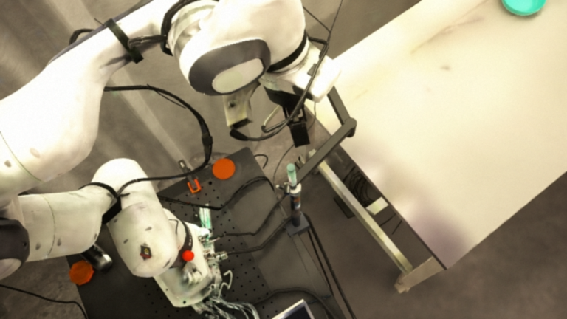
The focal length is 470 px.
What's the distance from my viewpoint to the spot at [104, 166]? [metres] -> The camera sees the spot at [104, 166] at a depth of 0.93 meters.
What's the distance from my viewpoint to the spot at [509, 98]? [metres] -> The camera sees the spot at [509, 98] at a depth of 1.54 meters.
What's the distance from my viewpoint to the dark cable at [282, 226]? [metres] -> The camera sees the dark cable at [282, 226] at a depth of 1.27 meters.
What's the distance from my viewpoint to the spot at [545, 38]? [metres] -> The camera sees the spot at [545, 38] at a depth of 1.62 meters.
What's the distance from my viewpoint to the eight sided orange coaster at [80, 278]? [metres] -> The camera sees the eight sided orange coaster at [80, 278] at a depth of 1.28 meters.
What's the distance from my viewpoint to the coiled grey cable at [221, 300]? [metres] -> The camera sees the coiled grey cable at [221, 300] at a depth of 1.20 meters.
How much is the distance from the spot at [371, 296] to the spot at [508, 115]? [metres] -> The Euclidean distance from the spot at [371, 296] to the spot at [508, 115] measures 0.97 meters.
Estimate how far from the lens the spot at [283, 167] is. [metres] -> The depth of the spot at [283, 167] is 2.27 meters.
